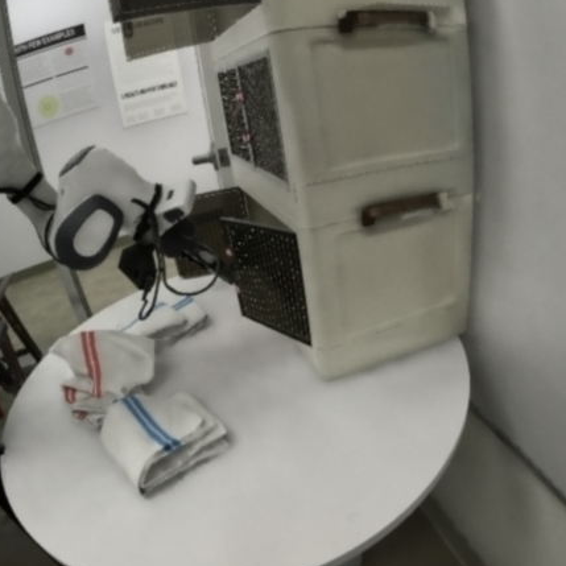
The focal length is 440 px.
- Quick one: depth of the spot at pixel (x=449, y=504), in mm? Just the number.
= 1030
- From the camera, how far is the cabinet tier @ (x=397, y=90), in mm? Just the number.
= 547
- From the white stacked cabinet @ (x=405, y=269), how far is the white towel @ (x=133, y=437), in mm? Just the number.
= 485
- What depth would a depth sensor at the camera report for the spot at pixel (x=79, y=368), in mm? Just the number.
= 696
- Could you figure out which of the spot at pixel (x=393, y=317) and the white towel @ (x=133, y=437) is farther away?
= spot at pixel (x=393, y=317)
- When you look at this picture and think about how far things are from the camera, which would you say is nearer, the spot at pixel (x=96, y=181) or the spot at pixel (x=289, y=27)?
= spot at pixel (x=289, y=27)
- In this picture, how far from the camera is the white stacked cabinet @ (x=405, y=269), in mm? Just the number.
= 669
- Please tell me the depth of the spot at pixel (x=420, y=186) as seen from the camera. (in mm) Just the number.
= 615
